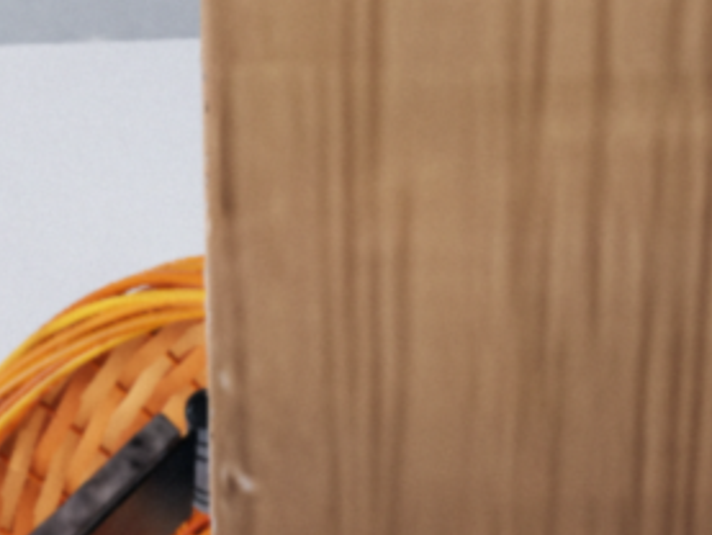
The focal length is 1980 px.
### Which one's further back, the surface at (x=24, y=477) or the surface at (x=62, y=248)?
the surface at (x=62, y=248)

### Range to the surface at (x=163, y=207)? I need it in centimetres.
85.4 cm

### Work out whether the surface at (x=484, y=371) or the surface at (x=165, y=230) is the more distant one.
the surface at (x=165, y=230)

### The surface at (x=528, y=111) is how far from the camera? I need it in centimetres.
6.4 cm

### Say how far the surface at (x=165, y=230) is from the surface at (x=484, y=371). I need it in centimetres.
78.6 cm

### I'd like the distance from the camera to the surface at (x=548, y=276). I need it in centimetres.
6.6 cm

